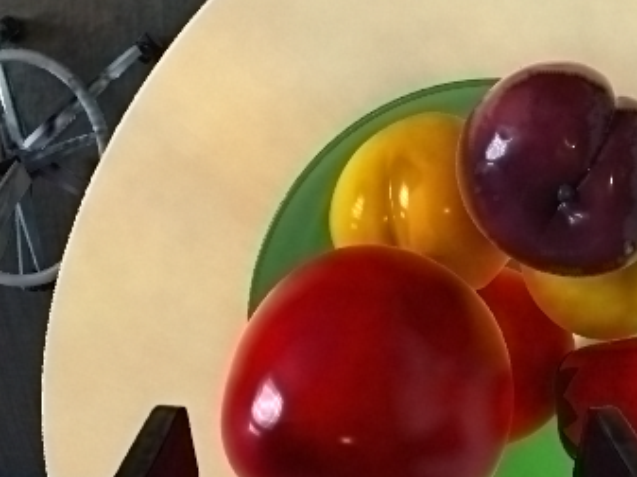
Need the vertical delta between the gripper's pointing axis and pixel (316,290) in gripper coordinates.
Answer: up by 2.8 cm
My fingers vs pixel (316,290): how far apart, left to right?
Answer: left by 1.7 cm
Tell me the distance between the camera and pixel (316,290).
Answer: 13.5 cm
